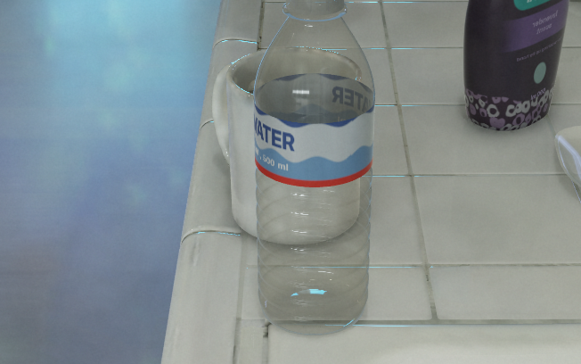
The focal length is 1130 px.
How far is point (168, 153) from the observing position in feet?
8.97

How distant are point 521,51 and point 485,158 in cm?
8.1

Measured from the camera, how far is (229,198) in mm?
756

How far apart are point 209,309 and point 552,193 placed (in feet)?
0.85

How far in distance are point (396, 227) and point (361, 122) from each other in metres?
0.17

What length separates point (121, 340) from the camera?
2104 millimetres

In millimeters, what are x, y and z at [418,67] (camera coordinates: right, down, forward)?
(107, -96, 942)

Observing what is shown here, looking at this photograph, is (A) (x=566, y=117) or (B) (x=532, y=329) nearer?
(B) (x=532, y=329)

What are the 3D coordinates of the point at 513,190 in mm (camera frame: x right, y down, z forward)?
(152, 6, 765)

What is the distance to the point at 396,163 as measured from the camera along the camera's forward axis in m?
0.80

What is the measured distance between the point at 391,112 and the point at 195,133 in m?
1.99

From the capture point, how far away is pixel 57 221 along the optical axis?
2.47 meters

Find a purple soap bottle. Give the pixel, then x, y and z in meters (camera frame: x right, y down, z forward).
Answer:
(500, 0), at (0.146, -0.126, 0.783)

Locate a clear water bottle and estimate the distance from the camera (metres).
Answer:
(309, 232), 0.587 metres

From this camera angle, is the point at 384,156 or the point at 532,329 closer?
the point at 532,329

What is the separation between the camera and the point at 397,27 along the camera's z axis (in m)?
1.02

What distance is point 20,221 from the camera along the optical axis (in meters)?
2.47

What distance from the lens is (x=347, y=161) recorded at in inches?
22.51
